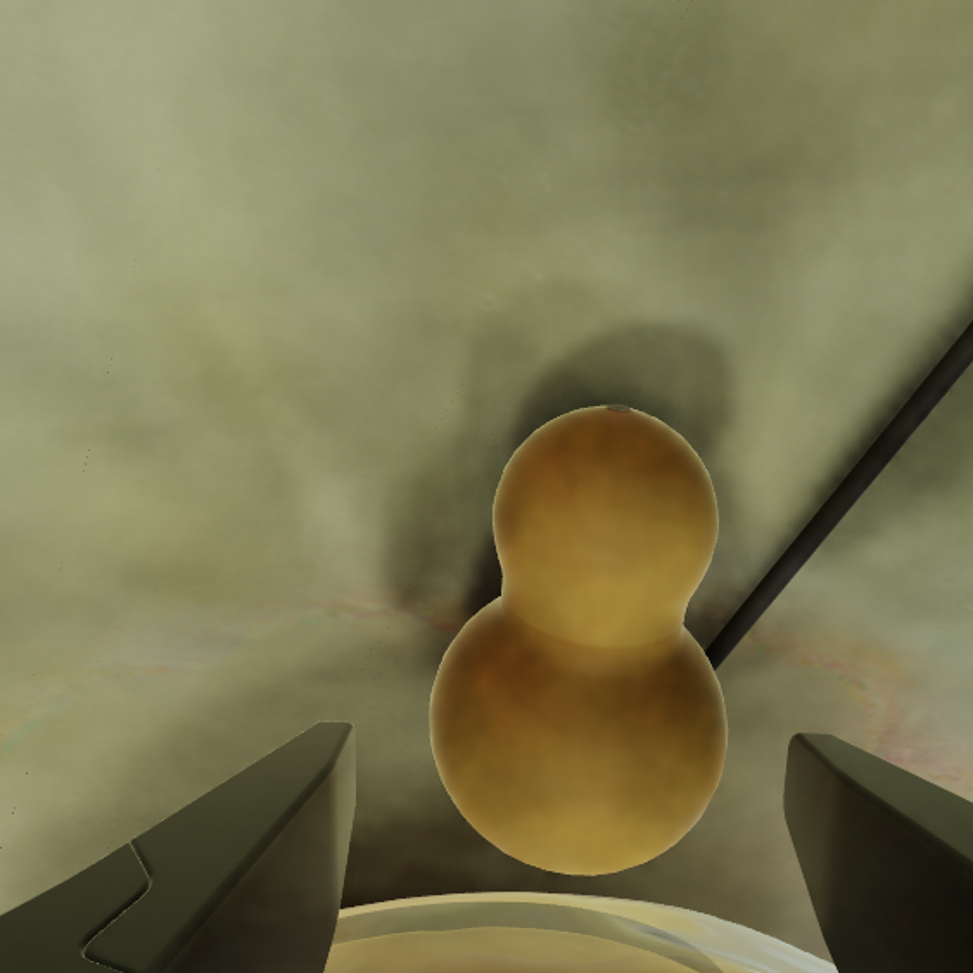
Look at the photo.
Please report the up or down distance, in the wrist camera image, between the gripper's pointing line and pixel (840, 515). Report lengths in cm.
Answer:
2.6cm up
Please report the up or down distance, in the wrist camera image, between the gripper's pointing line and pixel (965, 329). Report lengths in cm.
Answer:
5.0cm up
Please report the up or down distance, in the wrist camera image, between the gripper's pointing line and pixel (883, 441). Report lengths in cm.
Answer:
3.6cm up
